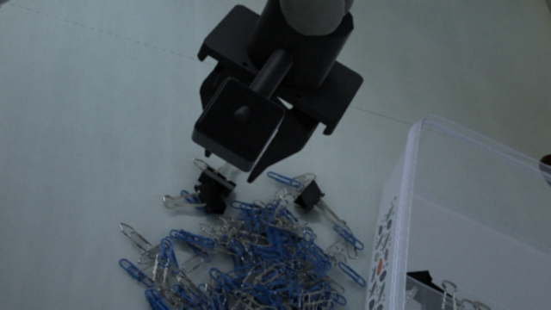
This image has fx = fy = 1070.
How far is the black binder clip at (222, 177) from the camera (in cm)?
81.1
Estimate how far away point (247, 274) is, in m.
0.71
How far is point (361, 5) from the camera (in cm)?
106.6
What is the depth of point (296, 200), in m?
0.80
